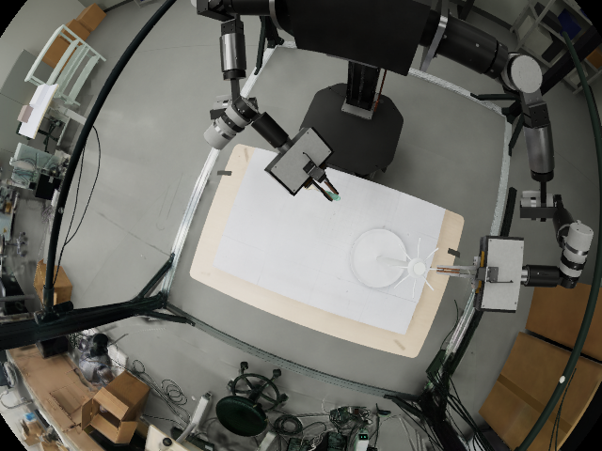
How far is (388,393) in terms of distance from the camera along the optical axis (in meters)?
1.31

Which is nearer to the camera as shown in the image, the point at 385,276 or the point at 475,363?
the point at 385,276

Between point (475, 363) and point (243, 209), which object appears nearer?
point (243, 209)

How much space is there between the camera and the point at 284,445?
1.36m

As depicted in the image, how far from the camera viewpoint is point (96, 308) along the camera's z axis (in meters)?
0.97

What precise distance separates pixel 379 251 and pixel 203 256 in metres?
0.68

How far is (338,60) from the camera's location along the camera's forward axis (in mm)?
1605

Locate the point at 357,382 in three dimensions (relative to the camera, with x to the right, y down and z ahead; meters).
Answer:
(0.376, 1.041, 1.356)

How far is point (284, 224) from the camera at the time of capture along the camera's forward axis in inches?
34.96

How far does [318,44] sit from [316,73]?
49.30 inches

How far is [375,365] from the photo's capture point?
4.468 ft

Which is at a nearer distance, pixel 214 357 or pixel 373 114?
pixel 373 114

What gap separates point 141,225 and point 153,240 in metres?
0.18

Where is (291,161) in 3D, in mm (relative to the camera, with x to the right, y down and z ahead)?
(-21, -139, 514)

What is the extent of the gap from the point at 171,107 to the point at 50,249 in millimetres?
1599

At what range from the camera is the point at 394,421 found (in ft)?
4.22

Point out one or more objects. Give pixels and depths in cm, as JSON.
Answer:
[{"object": "white hanging stand", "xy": [388, 255], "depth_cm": 81.9}]

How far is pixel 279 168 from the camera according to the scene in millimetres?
510
